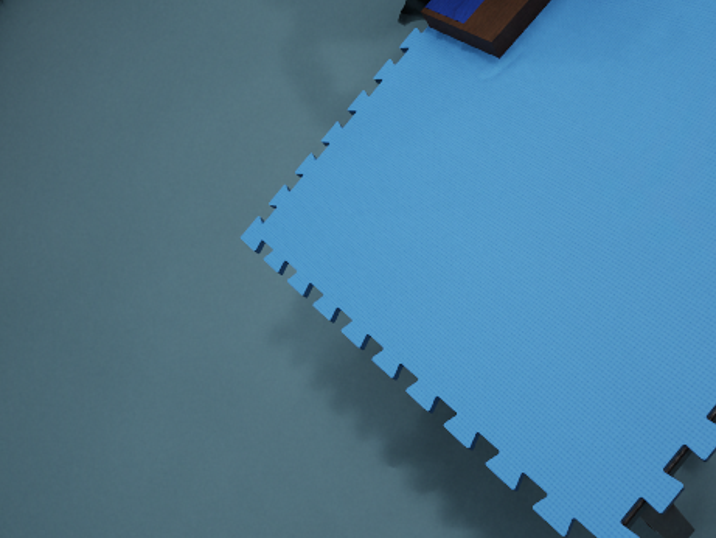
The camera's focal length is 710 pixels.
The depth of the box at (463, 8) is 0.92 meters.
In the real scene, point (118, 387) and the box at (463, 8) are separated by 1.08 meters, point to point.
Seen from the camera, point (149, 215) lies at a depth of 1.73 meters.
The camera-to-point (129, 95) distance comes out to 2.00 meters.
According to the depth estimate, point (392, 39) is 1.55 meters from the camera.
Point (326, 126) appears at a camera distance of 1.54 meters.
